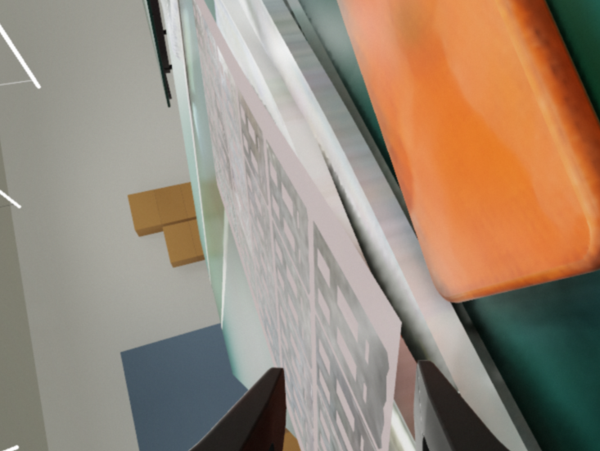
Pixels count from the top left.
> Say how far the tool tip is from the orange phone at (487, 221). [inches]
2.3 inches
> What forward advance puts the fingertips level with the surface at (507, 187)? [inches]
1.3 inches
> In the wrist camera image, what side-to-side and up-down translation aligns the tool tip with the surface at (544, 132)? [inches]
right: 1.6 inches, up: 2.0 inches
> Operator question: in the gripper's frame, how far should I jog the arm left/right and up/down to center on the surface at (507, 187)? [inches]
right: 1.5 inches, up: 1.3 inches
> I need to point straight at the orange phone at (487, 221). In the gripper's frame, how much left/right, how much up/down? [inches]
right: 1.4 inches, up: 0.8 inches
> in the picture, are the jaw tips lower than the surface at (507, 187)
yes
